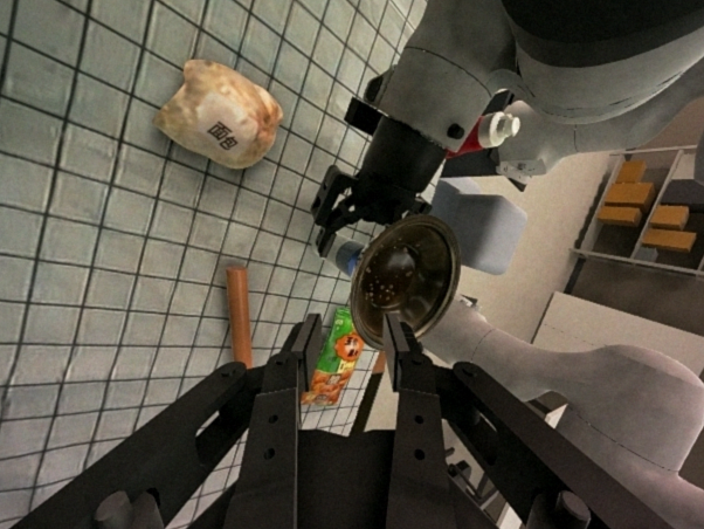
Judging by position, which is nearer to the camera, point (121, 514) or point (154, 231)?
point (121, 514)

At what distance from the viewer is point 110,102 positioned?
23.1 cm

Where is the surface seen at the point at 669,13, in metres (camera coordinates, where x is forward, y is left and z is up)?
(0.066, -0.099, 0.078)

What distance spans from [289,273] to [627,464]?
20.16 inches

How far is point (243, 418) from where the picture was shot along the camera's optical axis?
8.9cm

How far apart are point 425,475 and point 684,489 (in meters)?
0.477

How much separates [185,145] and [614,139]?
2.160ft

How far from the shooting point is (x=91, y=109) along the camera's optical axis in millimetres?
227

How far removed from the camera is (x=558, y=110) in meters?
0.151

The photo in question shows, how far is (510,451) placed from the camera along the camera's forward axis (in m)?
0.065

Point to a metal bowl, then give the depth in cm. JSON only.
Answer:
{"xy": [402, 258], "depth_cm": 24.2}

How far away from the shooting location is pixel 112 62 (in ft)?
0.736

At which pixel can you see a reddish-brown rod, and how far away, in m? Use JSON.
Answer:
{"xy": [242, 324], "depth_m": 0.333}

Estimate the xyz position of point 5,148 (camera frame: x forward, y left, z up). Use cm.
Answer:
(21.1, 30.9, 10.5)

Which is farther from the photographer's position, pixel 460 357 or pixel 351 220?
pixel 460 357

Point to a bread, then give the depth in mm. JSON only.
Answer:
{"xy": [214, 116], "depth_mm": 243}

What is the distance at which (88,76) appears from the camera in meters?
0.221

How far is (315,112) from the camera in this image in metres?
0.321

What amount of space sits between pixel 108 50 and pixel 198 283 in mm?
251

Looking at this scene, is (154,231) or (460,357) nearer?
(154,231)
